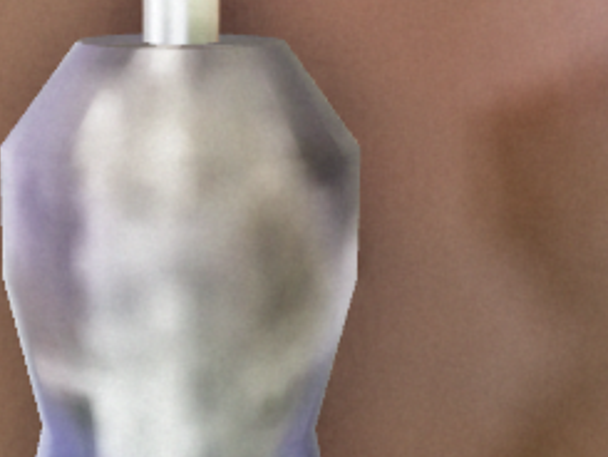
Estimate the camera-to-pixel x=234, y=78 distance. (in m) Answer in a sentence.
Measured from the camera, pixel x=234, y=78 is 0.094m away.
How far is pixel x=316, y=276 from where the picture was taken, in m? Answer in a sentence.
Along the camera's viewing axis, pixel x=316, y=276 is 0.096m out.
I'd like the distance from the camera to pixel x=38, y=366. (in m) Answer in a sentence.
The z-distance from the camera to pixel x=38, y=366 is 0.098m.
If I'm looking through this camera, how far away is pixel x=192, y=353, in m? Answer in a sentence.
In camera coordinates, pixel x=192, y=353 has a depth of 0.093m.
